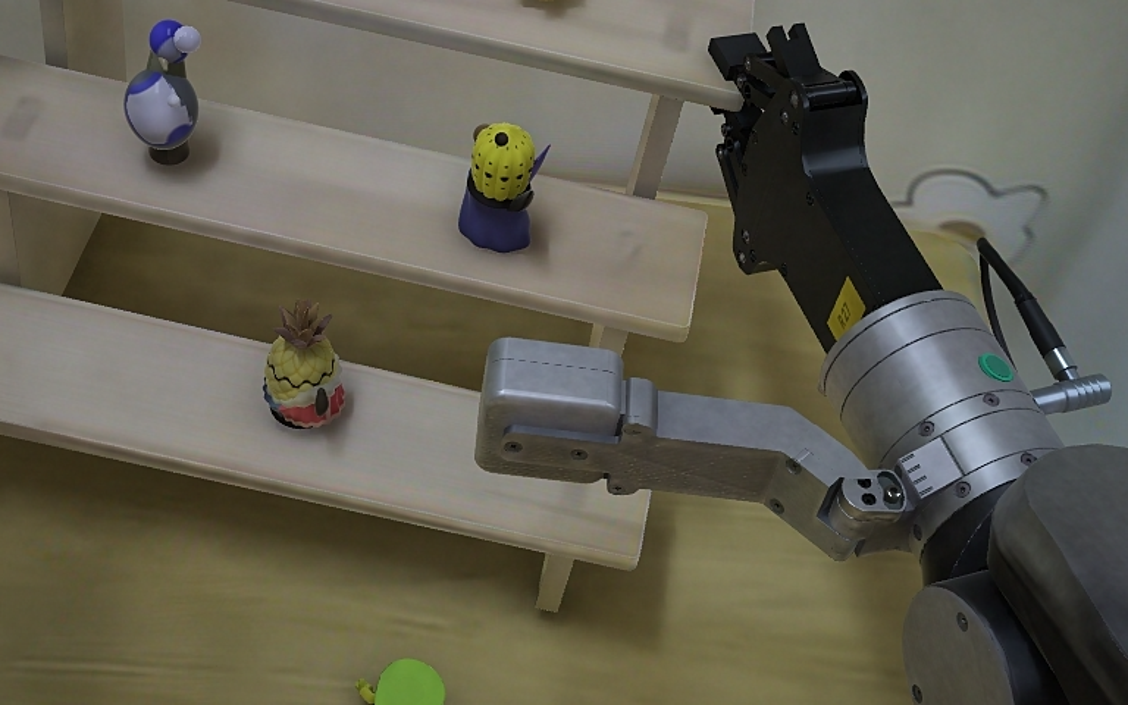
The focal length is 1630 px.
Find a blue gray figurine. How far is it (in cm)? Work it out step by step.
Position in the image: (172, 118)
Opposite edges: (124, 91), (195, 93)
Apparent size = √((195 − 124)² + (93 − 91)²) = 71 px
Real size ≈ 2.5 cm
Distance = focal length × real size ÷ apparent size = 1630 × 2.5 ÷ 71 = 57.4 cm
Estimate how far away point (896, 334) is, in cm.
51.2
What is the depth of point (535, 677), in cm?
64.4
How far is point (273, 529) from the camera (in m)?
0.67
